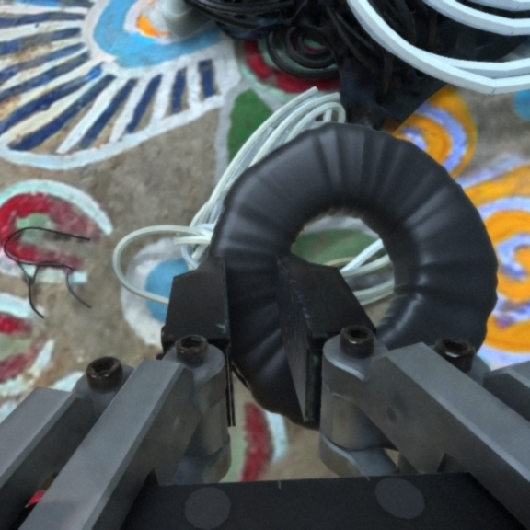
<question>Would you say the white cable coil at <482, 71> is less than 7.4cm from the gripper's fingertips?</question>
<answer>no</answer>
